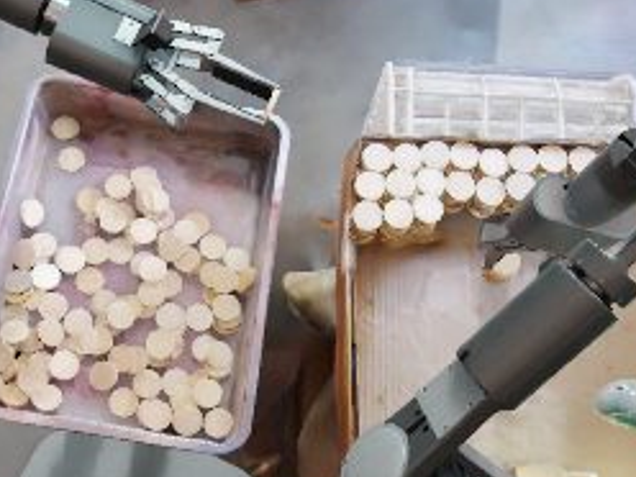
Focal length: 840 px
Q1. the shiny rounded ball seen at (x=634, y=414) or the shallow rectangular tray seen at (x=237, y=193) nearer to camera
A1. The nearer one is the shiny rounded ball.

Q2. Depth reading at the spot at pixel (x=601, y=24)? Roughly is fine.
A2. 6 ft or so.

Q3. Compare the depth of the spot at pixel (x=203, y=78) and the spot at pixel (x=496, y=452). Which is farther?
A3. The spot at pixel (x=203, y=78).

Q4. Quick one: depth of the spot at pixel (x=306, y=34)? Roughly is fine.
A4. Around 6 ft.

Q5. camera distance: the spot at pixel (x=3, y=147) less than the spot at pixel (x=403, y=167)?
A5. no

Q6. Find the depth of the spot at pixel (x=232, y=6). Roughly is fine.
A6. 6 ft.

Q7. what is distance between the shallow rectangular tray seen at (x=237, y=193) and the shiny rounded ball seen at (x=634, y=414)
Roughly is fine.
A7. Roughly 2 ft.

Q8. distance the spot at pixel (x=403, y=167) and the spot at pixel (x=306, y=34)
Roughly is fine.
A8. I get 3 ft.

